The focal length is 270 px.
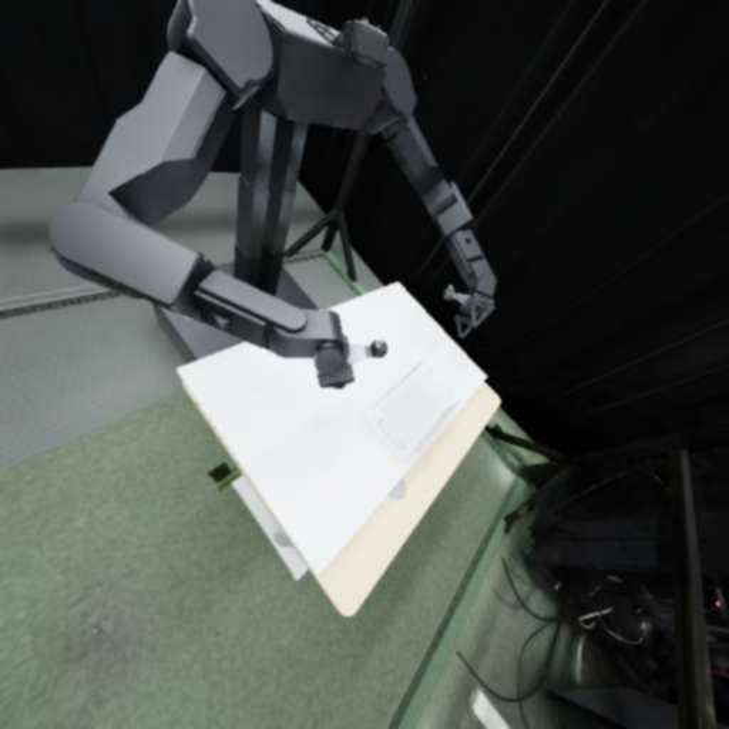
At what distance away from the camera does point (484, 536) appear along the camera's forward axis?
1.40 meters

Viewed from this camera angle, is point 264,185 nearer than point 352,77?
No

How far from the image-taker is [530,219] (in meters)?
1.39

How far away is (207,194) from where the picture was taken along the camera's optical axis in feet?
6.10

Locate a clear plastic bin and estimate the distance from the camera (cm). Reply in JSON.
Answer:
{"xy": [417, 396], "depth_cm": 81.2}

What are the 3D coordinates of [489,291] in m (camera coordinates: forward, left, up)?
(0.820, -0.373, 0.219)

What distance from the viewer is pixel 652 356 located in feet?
4.38

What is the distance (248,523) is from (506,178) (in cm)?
194.3

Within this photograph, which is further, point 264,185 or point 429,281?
point 429,281

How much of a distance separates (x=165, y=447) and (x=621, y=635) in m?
2.29

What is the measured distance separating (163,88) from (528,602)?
2.08m

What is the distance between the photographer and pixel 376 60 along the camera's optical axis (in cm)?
48.0

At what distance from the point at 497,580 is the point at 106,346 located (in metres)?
2.05

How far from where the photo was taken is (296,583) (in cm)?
100.8

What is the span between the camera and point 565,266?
1404mm

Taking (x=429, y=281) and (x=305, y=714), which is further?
(x=429, y=281)

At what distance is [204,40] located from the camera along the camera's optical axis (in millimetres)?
372

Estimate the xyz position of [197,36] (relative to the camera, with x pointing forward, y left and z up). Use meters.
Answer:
(0.366, 0.223, 0.438)
